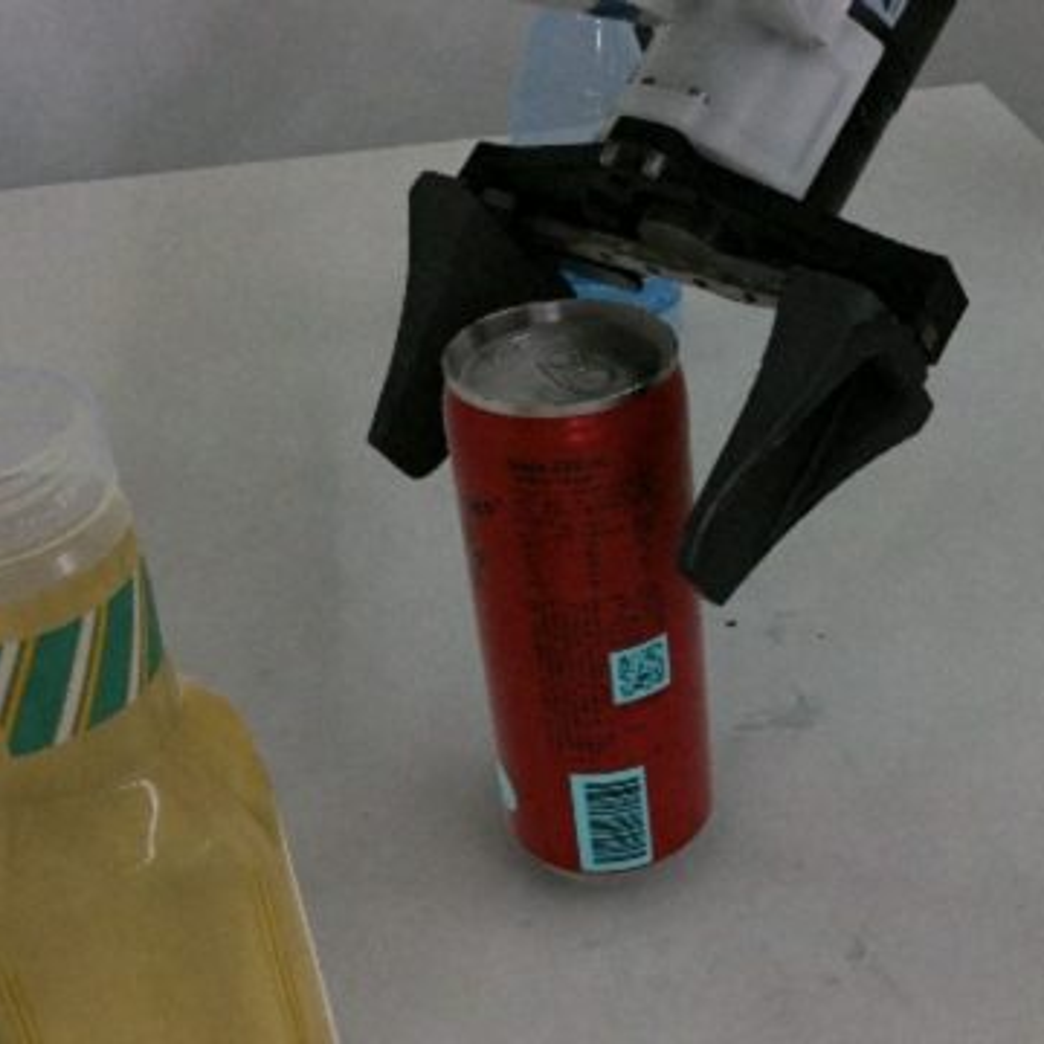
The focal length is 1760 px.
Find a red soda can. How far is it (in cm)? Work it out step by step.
Position in the image: (636, 790)
Opposite edges: (559, 298), (598, 884)
Size in pixels = sqrt((598 - 559)^2 + (884 - 298)^2) = 587 px
Real size: about 15.1 cm
Distance from the camera = focal length * real size / size in pixels = 1760 * 15.1 / 587 = 45.3 cm
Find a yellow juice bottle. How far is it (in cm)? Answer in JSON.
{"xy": [146, 862], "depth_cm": 29.3}
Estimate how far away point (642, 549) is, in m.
0.41
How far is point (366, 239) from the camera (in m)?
0.83
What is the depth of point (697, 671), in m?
0.45
